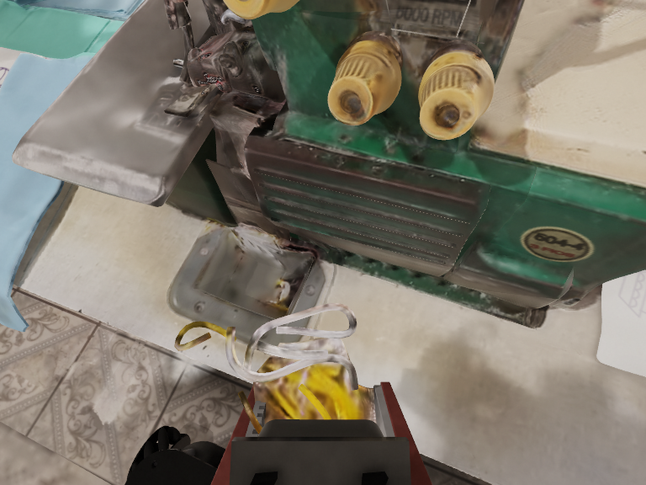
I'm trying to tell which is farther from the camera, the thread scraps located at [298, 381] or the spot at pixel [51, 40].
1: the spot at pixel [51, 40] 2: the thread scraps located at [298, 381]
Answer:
1
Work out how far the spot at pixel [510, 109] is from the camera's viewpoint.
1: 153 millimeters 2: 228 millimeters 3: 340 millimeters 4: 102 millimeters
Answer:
1
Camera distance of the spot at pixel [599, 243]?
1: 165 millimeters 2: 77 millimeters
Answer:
1
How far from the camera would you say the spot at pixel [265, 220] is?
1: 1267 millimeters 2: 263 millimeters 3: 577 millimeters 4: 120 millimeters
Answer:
2
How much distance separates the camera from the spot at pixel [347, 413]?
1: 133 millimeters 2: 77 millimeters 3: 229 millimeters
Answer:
1
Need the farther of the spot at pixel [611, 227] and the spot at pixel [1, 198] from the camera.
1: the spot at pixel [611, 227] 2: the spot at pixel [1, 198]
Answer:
2
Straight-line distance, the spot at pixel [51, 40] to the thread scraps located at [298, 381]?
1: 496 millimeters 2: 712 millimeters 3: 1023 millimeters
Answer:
1
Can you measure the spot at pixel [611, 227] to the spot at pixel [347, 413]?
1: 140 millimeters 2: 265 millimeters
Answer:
1
